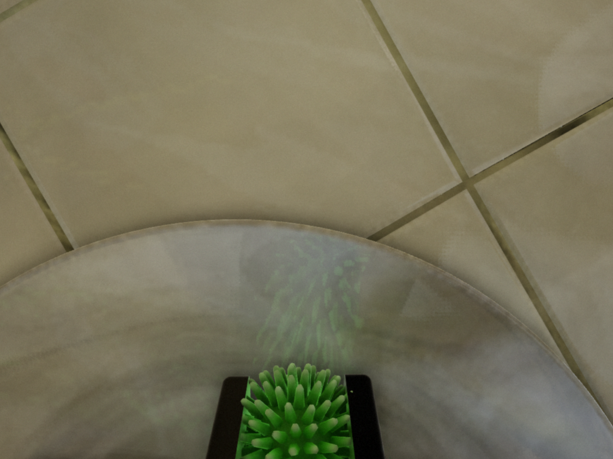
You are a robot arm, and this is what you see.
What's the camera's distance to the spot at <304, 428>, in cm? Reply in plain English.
Somewhere near 12.9cm.
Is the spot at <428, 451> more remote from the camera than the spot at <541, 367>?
yes
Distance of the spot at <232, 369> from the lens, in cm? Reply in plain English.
About 16.4cm from the camera.
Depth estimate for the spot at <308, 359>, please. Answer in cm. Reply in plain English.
I'd estimate 16.3cm.
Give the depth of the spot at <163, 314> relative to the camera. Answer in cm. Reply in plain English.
The spot at <163, 314> sits about 15.6cm away.
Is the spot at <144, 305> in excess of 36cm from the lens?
no
